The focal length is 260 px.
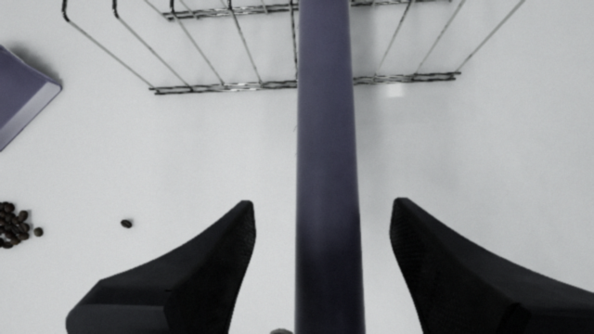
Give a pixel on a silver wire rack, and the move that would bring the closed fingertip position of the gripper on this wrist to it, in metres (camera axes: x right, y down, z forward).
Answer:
(64, 2), offset (-0.164, -0.132, 0.045)

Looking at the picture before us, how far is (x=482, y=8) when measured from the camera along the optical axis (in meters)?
0.252

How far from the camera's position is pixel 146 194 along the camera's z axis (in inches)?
10.38

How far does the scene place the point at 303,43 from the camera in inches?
5.14

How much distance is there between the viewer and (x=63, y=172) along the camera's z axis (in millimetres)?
272

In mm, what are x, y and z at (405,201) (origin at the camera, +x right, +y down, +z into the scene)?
(46, 15, 108)

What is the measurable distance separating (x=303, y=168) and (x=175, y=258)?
60 mm

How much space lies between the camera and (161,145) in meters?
0.266

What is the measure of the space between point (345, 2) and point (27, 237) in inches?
14.58

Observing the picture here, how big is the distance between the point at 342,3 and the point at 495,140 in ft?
0.677

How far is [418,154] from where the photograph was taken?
0.247 meters

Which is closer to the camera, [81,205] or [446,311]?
[446,311]

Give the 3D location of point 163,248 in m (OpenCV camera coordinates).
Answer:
(-0.135, 0.082, 0.258)

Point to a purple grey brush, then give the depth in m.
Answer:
[318,110], 0.116 m

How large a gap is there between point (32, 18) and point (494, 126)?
0.505 m

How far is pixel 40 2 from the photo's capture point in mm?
289

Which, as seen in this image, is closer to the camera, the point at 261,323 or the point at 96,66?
the point at 261,323

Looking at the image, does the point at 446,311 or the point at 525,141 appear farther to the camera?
the point at 525,141

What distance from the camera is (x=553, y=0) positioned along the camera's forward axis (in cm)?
24.8
